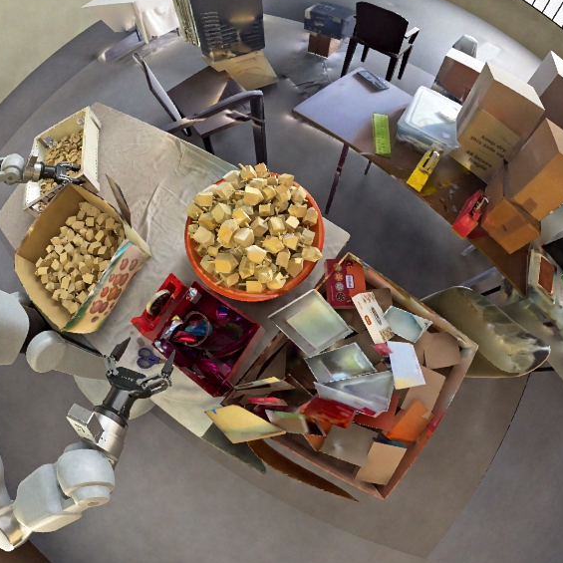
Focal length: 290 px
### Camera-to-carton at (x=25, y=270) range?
about 29.8 inches

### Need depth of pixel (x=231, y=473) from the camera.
about 54.0 inches

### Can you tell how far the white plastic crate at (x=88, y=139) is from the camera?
about 37.4 inches

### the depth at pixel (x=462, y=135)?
about 37.9 inches

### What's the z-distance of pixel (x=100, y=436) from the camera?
about 13.2 inches

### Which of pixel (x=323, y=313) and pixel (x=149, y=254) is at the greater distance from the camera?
pixel (x=149, y=254)

